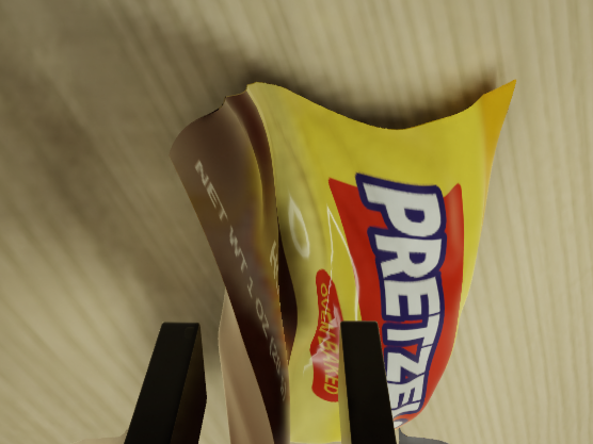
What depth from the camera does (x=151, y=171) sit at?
0.522ft

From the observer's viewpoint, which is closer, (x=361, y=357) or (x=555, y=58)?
(x=361, y=357)

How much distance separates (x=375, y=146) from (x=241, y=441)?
0.255 ft

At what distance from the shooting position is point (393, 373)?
175 mm

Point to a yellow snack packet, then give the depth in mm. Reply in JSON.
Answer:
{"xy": [406, 239], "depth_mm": 164}

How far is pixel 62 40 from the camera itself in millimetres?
137

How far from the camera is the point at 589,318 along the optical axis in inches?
10.83

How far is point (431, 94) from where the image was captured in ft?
0.605

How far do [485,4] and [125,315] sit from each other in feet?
0.383

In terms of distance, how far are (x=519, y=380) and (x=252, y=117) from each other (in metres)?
0.188

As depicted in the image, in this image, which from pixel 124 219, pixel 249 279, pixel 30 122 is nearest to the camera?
pixel 249 279

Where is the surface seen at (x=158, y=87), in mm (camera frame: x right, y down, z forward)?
(-29, -28, 150)

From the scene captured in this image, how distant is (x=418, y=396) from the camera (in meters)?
0.189

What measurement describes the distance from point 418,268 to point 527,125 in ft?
0.216

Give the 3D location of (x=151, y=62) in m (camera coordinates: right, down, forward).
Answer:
(-0.029, -0.032, 0.147)

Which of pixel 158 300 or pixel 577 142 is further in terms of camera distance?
pixel 577 142

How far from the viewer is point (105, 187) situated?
156mm

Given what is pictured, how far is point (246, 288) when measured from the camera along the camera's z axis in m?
0.115
